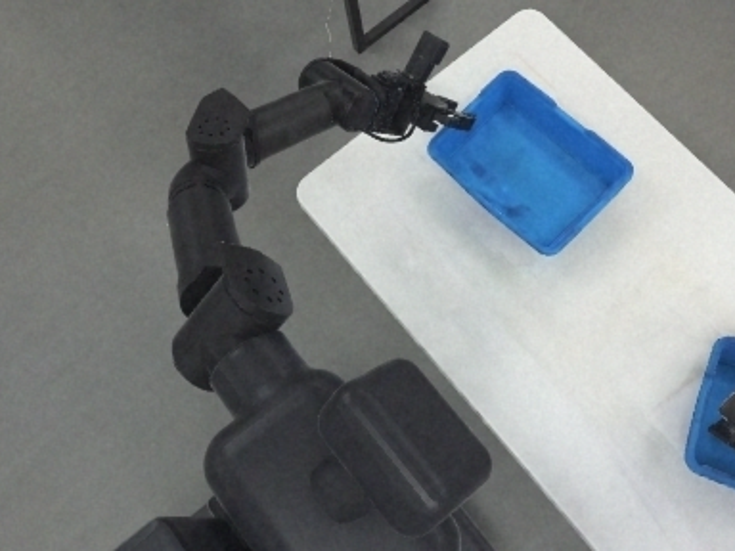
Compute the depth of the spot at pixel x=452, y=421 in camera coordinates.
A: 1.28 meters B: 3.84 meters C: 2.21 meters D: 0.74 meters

D

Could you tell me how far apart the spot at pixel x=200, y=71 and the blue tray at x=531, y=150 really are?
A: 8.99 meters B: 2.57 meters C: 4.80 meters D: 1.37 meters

D

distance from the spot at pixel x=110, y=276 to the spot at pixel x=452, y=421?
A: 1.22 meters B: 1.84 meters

B

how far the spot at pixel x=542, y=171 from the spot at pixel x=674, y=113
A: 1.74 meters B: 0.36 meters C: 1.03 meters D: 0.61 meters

C

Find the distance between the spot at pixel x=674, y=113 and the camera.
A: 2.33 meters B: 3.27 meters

A

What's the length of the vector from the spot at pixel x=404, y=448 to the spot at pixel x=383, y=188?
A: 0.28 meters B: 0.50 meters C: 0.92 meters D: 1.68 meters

C

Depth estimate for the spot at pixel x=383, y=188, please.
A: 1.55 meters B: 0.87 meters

A

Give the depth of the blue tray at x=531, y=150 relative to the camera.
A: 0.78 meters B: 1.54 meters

B

